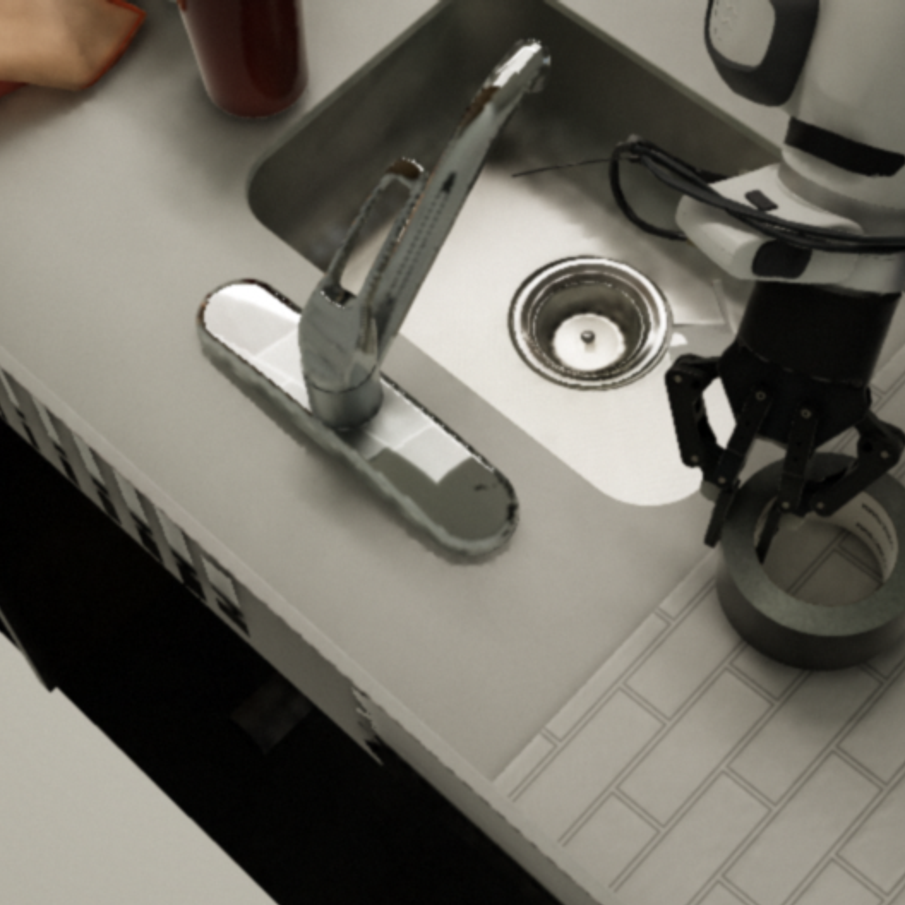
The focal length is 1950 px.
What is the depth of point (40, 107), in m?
1.351
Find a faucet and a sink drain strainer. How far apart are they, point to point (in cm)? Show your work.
Faucet: pixel (491, 122), depth ≈ 113.5 cm
Sink drain strainer: pixel (600, 323), depth ≈ 143.8 cm
Difference in the image plane ≈ 13.9 cm
Depth difference = 143.8 − 113.5 = 30.3 cm
Total distance = √(difference in the image plane² + depth difference²) = √(13.9² + 30.3²) = 33.3 cm
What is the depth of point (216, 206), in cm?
129.6
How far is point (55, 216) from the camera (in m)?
1.306
